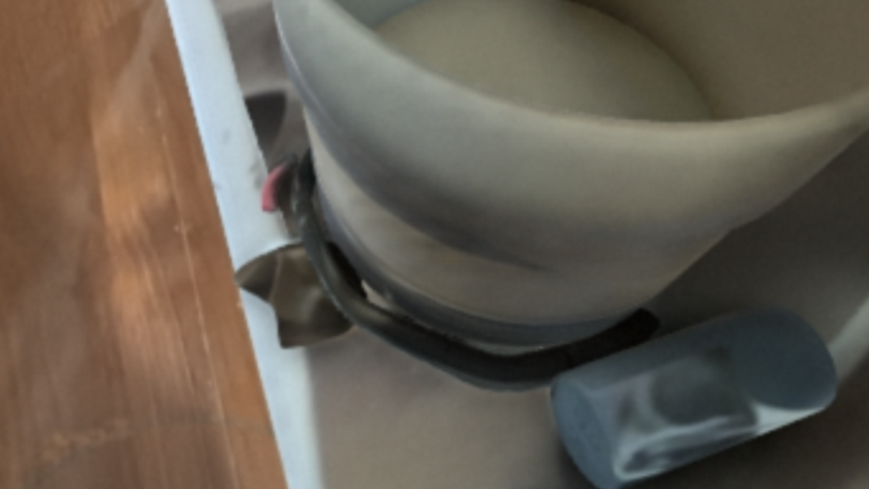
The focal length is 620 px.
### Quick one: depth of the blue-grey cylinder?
168 mm

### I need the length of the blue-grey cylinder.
77 mm

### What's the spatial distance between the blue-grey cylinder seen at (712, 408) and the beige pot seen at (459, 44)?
151 mm

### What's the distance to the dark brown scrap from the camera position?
211 mm

